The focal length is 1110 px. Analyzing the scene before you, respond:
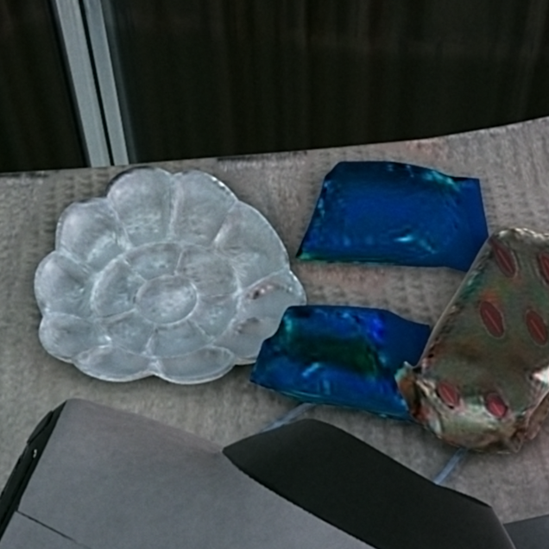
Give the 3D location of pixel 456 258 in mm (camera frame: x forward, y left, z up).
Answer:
(719, -118, 10)

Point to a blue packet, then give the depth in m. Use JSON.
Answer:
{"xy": [360, 361], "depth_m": 0.651}

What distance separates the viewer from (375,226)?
71.8 centimetres

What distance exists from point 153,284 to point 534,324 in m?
0.241

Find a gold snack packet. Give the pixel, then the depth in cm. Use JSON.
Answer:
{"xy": [489, 401], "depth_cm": 61.8}

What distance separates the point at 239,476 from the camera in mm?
278

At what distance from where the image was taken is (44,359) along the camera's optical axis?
2.241 feet

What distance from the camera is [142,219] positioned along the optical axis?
0.753m

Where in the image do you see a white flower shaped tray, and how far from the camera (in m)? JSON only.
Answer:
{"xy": [104, 297], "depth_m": 0.708}

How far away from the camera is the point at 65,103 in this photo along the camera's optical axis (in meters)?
1.200

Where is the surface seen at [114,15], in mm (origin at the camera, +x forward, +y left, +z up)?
(1112, 161, 260)

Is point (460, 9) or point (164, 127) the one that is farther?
point (164, 127)

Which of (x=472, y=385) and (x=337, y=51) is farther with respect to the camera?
(x=337, y=51)

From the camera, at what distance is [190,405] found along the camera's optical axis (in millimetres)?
661

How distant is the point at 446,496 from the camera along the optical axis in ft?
0.889

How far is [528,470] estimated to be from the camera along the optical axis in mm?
630

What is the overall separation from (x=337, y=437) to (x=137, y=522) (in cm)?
5.7

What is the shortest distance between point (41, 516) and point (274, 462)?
0.242 feet

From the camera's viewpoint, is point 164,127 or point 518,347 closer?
point 518,347

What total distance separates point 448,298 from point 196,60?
0.501m
